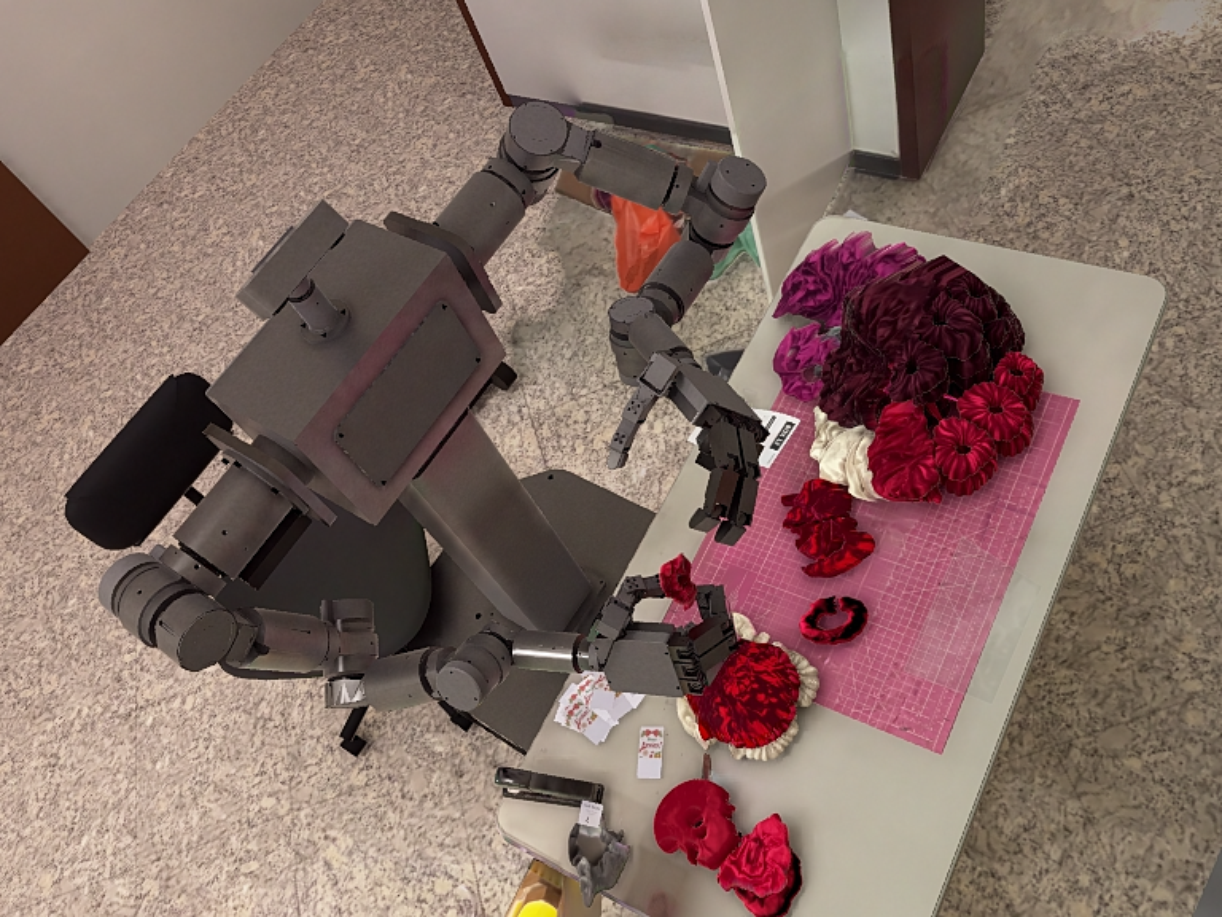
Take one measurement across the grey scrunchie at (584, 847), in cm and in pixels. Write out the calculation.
True size ≈ 12.4 cm
Edges: (582, 800), (610, 888)
Size in the image = √((610 - 582)² + (888 - 800)²) = 92 px
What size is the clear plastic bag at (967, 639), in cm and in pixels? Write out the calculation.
True size ≈ 20.8 cm
Edges: (947, 687), (1002, 560)
Size in the image = √((1002 - 947)² + (687 - 560)²) = 138 px
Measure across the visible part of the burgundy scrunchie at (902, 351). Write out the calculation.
True size ≈ 9.9 cm
Edges: (902, 402), (921, 340)
Size in the image = √((921 - 902)² + (402 - 340)²) = 65 px
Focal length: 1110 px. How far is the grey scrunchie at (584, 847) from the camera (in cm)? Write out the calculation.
Depth = focal length × true size / size in the image = 1110 × 12.4 / 92 = 149.6 cm
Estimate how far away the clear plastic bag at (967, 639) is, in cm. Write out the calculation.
Depth = focal length × true size / size in the image = 1110 × 20.8 / 138 = 167.3 cm
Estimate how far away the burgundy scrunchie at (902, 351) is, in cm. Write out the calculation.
Depth = focal length × true size / size in the image = 1110 × 9.9 / 65 = 169.1 cm
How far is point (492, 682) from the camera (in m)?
1.403
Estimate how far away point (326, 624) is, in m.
1.522
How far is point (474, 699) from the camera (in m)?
1.385
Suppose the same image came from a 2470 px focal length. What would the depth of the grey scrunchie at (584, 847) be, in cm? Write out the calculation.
Depth = focal length × true size / size in the image = 2470 × 12.4 / 92 = 332.9 cm
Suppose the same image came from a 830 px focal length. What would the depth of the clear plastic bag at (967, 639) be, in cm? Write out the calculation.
Depth = focal length × true size / size in the image = 830 × 20.8 / 138 = 125.1 cm
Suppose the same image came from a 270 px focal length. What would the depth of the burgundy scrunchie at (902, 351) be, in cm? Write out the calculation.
Depth = focal length × true size / size in the image = 270 × 9.9 / 65 = 41.1 cm
